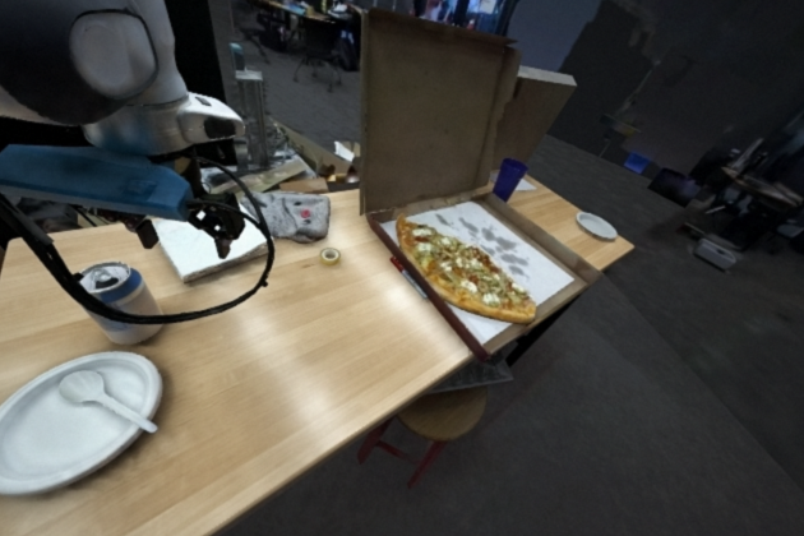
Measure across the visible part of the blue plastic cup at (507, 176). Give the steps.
Real size ≈ 14.1 cm
Edge pixels: (496, 196), (518, 160)
Size in the image = √((518 − 496)² + (196 − 160)²) = 42 px
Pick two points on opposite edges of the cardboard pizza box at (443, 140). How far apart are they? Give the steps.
Real size ≈ 73.9 cm
Edge pixels: (397, 12), (516, 339)
Size in the image = √((516 − 397)² + (339 − 12)²) = 348 px
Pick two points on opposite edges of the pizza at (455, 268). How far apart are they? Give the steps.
Real size ≈ 40.3 cm
Edge pixels: (397, 222), (524, 324)
Size in the image = √((524 − 397)² + (324 − 222)²) = 163 px
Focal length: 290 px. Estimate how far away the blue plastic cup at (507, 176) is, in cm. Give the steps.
Distance from the camera = focal length × real size / size in the image = 290 × 14.1 / 42 = 97.4 cm
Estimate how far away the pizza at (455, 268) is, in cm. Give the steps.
Distance from the camera = focal length × real size / size in the image = 290 × 40.3 / 163 = 71.7 cm
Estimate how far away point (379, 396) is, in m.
0.464
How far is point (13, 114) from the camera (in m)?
0.169
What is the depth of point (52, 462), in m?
0.320
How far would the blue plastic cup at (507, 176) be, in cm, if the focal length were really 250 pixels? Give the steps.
Distance from the camera = focal length × real size / size in the image = 250 × 14.1 / 42 = 83.9 cm
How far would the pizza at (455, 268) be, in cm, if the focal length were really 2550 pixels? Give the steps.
Distance from the camera = focal length × real size / size in the image = 2550 × 40.3 / 163 = 630.5 cm
